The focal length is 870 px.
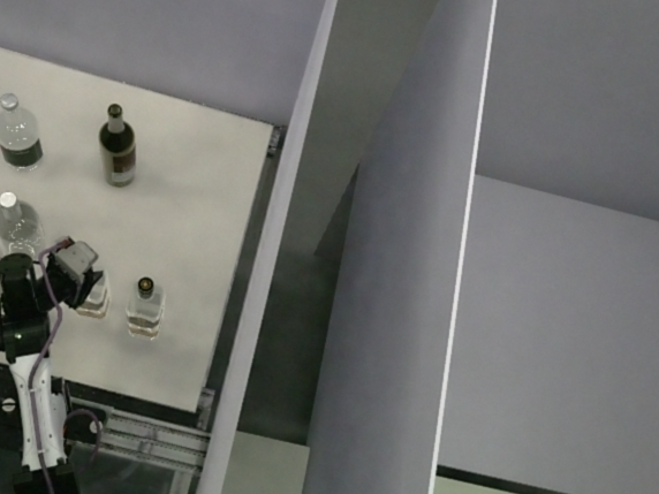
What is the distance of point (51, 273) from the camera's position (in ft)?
4.940

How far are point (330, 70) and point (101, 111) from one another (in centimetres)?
122.3

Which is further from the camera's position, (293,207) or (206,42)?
(293,207)

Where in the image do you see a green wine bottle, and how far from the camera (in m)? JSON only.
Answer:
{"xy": [115, 134], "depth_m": 1.749}

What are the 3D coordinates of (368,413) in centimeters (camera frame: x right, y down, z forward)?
(5.8, 25.0, 131.0)

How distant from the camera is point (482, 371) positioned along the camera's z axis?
1.951 meters

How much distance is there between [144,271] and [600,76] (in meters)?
1.022

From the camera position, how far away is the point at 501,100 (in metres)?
1.828

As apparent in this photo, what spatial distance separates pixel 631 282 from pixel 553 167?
0.346 m

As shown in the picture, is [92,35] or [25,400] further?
[92,35]

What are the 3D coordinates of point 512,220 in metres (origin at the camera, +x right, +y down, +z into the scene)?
(0.439, -0.064, 2.104)

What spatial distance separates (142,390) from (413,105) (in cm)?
80.1

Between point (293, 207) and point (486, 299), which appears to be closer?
point (486, 299)

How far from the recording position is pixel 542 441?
192.0cm

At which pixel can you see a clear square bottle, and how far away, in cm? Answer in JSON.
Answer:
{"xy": [141, 318], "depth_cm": 167.8}

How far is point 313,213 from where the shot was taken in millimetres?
2851

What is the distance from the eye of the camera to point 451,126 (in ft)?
4.018

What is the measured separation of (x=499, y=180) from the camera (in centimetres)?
213.6

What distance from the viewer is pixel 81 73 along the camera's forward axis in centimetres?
202.6
